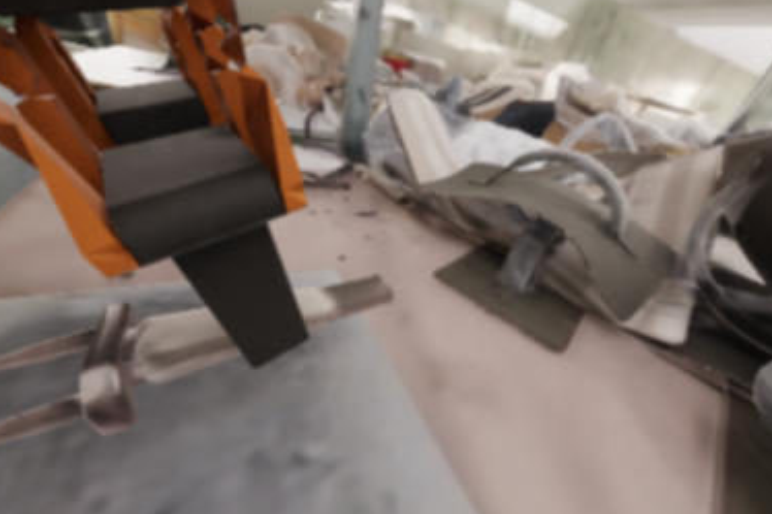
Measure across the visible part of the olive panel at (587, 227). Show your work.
Real size ≈ 21.0 cm
Opposite edges: (492, 163), (664, 279)
Size in the image = √((664 − 492)² + (279 − 163)²) = 207 px
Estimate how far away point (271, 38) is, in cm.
60.6
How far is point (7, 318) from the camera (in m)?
0.129
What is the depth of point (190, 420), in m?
0.112
